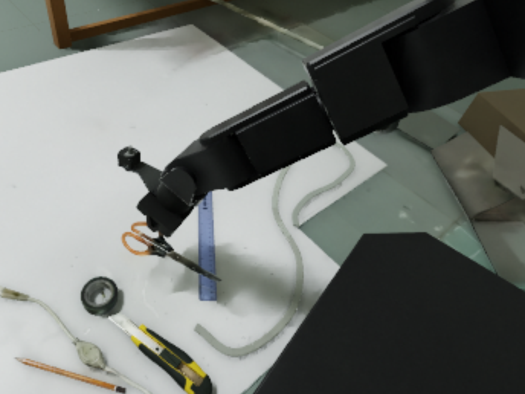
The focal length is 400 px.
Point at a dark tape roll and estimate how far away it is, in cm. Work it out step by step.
Pixel: (93, 284)
Opposite edges: (80, 296), (119, 296)
Size in the image = 119 − 80 = 39 px
Actual size ≈ 6.0 cm
Distance = focal length × actual size / size in the image = 400 × 6.0 / 39 = 61.5 cm
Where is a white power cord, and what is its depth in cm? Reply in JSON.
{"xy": [93, 356], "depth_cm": 57.9}
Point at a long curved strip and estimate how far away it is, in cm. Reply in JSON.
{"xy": [269, 338], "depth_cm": 63.7}
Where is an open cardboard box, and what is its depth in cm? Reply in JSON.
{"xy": [508, 147], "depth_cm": 91.4}
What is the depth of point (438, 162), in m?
0.984
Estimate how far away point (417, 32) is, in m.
0.399
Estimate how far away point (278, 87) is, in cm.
114.4
